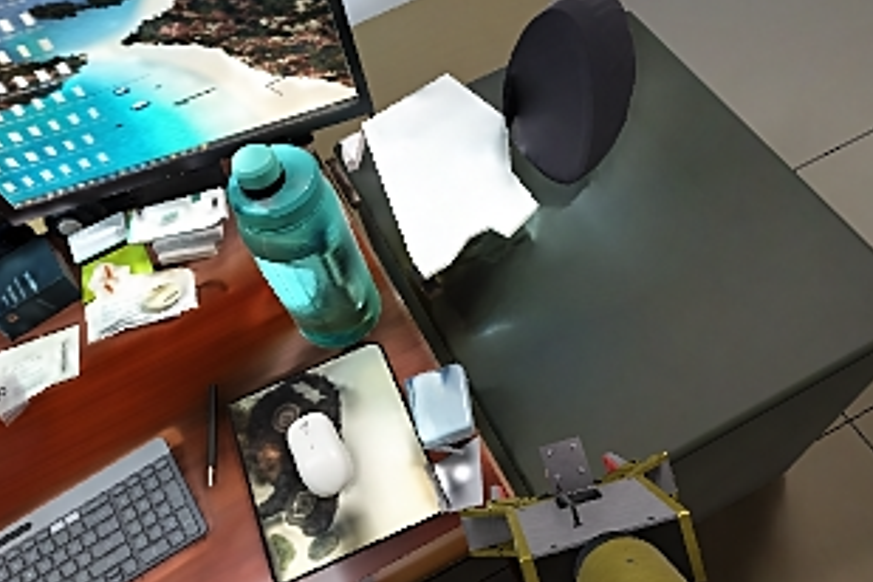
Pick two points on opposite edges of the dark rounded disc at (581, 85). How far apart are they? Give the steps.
Real span: about 19.5 cm
Edges: (506, 68), (629, 97)
Span in pixels = sqrt((629 - 506)^2 + (97 - 68)^2) = 126 px
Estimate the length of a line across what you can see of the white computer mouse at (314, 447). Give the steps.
Real span: about 10.0 cm
Edges: (300, 418), (337, 491)
Span in pixels = sqrt((337 - 300)^2 + (491 - 418)^2) = 82 px
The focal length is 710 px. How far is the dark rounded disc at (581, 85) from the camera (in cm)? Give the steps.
Distance = focal length * real span / span in pixels = 710 * 19.5 / 126 = 109.9 cm
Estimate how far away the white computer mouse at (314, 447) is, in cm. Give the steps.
Distance = focal length * real span / span in pixels = 710 * 10.0 / 82 = 86.6 cm
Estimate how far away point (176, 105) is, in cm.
88.8
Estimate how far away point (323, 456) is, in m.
0.798
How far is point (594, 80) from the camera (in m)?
1.014
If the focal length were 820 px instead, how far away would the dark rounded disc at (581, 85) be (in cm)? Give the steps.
Distance = focal length * real span / span in pixels = 820 * 19.5 / 126 = 126.9 cm
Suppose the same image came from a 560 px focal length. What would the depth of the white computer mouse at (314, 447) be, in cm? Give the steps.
Distance = focal length * real span / span in pixels = 560 * 10.0 / 82 = 68.3 cm
